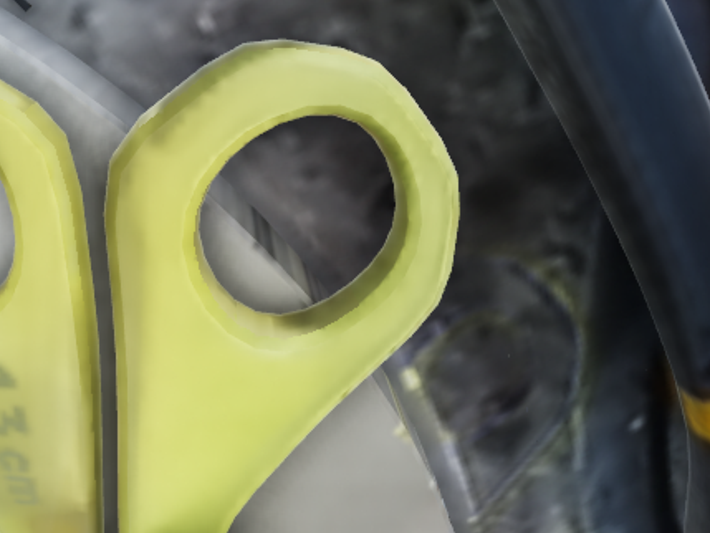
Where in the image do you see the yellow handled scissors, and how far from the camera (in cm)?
[227,358], 7.1 cm

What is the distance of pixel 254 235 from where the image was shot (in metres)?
0.076

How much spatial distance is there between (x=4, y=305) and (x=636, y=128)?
0.065 meters

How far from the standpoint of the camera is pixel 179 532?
80 millimetres

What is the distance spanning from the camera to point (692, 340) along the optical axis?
8.3 cm

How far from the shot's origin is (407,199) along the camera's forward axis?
69 mm

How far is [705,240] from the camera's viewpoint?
0.254 ft

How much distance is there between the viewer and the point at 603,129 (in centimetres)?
7.2

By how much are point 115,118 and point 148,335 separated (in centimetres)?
2.1

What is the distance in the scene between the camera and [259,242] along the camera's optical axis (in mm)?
76

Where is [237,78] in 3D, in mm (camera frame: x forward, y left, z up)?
(62, 10, 16)

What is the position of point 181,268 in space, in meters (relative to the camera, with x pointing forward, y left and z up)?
(0.067, 0.016, 0.000)

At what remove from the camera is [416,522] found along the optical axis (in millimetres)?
93

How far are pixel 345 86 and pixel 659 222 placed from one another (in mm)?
37
